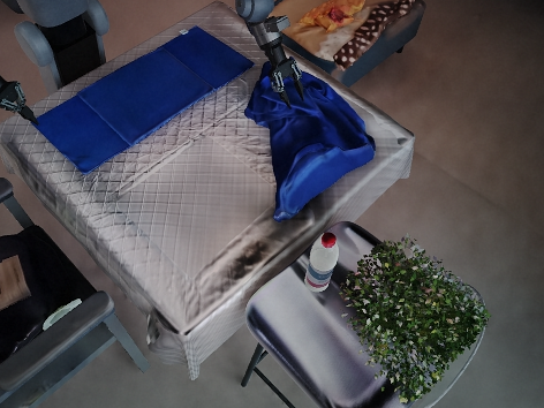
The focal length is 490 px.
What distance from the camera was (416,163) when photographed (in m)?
2.426

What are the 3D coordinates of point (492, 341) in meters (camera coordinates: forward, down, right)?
(1.939, 0.539, 0.863)

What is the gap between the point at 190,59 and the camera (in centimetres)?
168.6

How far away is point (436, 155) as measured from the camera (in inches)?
96.85

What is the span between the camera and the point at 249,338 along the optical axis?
6.228ft

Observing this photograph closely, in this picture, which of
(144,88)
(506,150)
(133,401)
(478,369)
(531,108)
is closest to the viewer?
(144,88)

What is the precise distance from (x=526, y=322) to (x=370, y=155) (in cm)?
109.1

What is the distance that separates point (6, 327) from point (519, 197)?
217.3 centimetres

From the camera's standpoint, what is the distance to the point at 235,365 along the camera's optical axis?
1.837 m

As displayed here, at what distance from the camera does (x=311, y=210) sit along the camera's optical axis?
137.7cm

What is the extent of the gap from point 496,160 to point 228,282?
1.765 metres

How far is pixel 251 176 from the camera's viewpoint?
4.694ft

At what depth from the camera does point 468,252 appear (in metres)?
2.157

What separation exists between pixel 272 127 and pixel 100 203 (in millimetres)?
553

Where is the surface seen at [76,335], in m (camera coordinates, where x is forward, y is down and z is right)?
(1.218, 0.332, -0.493)

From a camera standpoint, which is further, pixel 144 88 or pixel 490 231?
pixel 490 231

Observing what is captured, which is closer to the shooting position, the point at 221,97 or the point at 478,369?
the point at 221,97

